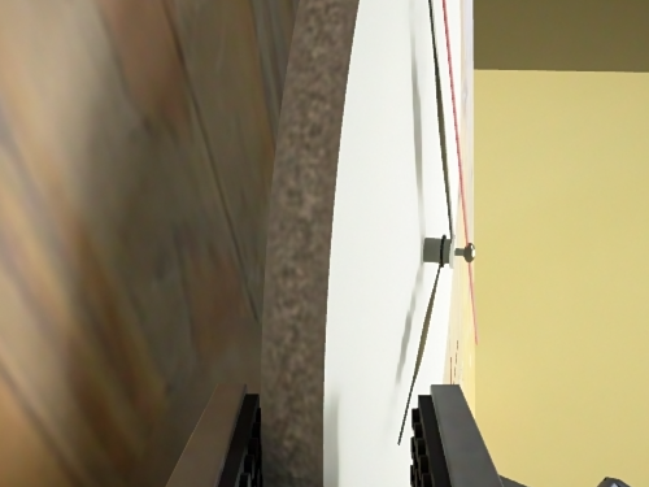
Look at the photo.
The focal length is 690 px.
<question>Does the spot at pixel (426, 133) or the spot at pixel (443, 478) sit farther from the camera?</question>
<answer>spot at pixel (426, 133)</answer>
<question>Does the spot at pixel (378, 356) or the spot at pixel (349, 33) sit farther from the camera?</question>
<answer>spot at pixel (378, 356)</answer>
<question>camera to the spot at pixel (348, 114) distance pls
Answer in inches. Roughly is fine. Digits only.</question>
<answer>4</answer>
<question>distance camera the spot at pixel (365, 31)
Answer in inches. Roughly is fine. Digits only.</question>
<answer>4</answer>
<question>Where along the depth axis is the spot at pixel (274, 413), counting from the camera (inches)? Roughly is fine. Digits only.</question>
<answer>4</answer>
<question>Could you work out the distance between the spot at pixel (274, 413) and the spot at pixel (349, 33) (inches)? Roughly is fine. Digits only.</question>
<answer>2</answer>
